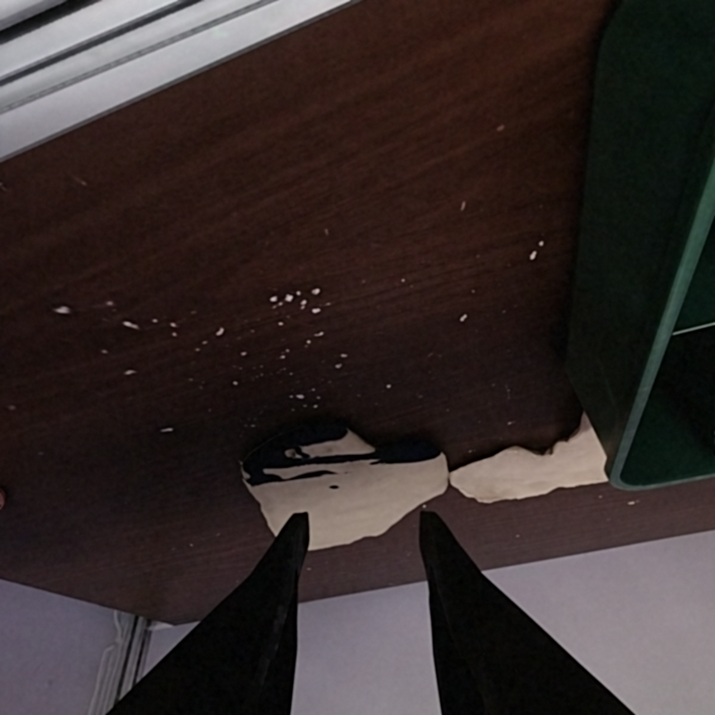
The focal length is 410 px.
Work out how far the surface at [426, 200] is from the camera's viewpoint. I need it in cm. 18.8
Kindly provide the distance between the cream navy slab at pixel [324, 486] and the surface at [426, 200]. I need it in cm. 25.6
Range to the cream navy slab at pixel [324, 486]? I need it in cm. 35.6
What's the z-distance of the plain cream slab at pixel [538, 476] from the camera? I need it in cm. 39.6
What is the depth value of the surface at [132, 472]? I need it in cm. 34.1
